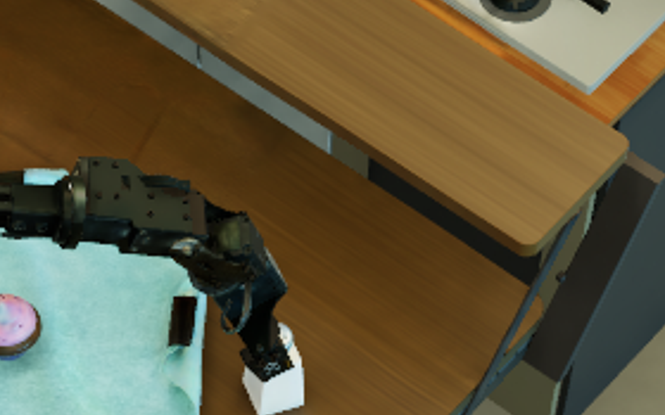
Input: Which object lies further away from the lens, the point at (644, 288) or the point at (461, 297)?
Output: the point at (644, 288)
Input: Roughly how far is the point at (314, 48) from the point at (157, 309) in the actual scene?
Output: approximately 0.22 m
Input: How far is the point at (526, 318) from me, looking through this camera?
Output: approximately 1.98 m
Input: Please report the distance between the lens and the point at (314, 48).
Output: approximately 1.96 m
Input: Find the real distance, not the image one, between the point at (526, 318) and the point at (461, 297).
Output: approximately 0.05 m
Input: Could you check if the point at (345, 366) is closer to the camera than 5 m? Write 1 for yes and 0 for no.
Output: 1
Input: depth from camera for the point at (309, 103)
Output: approximately 1.93 m
